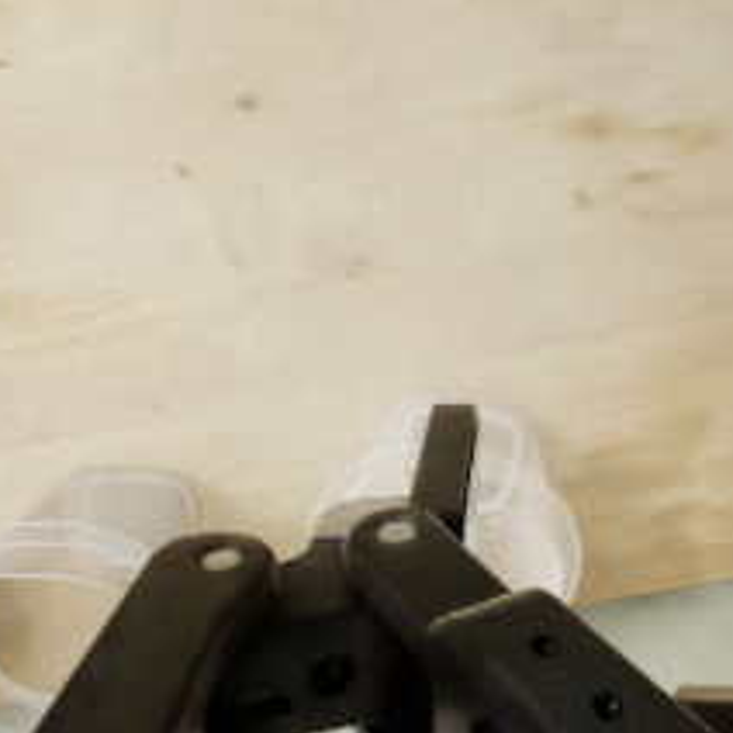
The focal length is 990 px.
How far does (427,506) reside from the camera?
0.125 m

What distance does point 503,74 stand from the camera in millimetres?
257

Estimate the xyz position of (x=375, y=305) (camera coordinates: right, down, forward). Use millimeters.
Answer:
(4, -18, 297)

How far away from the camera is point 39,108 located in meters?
0.284

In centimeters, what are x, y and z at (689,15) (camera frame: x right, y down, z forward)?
(8.3, -9.0, 24.2)

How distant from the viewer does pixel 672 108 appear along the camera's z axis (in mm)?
254

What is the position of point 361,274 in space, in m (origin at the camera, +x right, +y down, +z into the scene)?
(0.000, -0.027, 0.293)

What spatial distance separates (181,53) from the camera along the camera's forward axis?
0.270m

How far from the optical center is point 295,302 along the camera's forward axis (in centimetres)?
30.0

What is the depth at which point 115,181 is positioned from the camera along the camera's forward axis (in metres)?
0.291

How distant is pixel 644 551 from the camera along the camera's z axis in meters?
0.325

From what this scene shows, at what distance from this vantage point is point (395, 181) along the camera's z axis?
0.908 feet
